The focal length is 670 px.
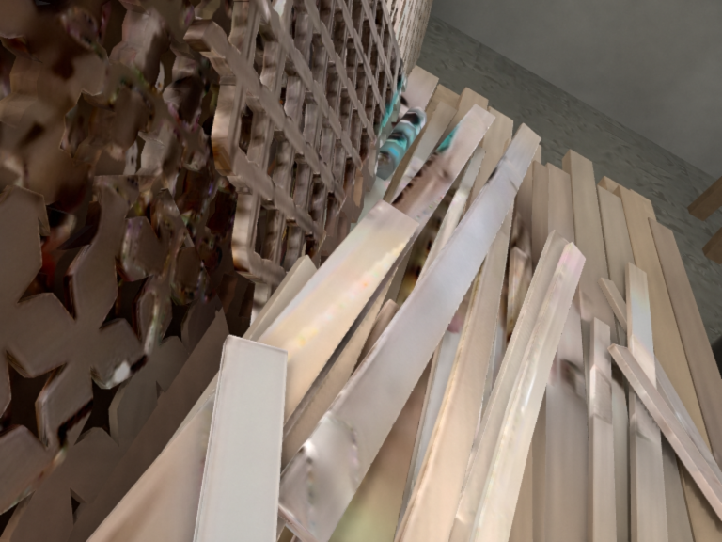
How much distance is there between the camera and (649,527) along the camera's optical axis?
0.469 meters

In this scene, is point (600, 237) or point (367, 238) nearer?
point (367, 238)

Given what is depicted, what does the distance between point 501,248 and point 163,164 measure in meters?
0.314

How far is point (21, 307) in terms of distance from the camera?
312mm

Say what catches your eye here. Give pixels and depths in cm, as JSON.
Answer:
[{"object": "long wooden strip", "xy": [379, 248], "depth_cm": 46.1}, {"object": "lattice panel", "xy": [379, 97], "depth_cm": 68.2}]

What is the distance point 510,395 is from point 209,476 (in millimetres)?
231

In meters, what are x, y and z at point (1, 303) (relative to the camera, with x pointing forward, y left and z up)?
(0.300, 0.161, -0.015)

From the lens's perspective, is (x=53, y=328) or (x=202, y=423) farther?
(x=53, y=328)

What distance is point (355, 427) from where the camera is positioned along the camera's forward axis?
0.344m

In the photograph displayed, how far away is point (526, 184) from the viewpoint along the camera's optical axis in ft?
2.560

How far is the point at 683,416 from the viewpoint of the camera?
61.5 centimetres

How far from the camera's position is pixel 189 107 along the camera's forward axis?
1.478 ft

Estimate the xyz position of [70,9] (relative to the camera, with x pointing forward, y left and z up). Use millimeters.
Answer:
(329, 142, 128)

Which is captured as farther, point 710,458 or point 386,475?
point 710,458

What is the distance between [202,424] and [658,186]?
1835mm

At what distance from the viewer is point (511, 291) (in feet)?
1.962

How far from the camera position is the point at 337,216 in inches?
21.29

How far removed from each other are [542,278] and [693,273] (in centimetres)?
116.4
